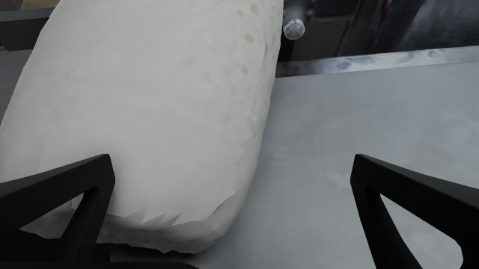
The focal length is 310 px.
end effector to pixel (x=429, y=125) axial - 0.142 metres
alignment offset from the gripper axis to pixel (x=435, y=167) - 0.166 metres right and 0.074 metres down
forward gap from the jaw tips along the gripper's pointing direction to pixel (x=203, y=49) - 0.058 metres
tool-frame up/down offset to pixel (x=203, y=49) - 0.035 metres up
pixel (x=429, y=125) lateral displacement from the gripper axis - 0.174 metres right
side offset from the gripper to pixel (x=203, y=49) - 0.016 metres left
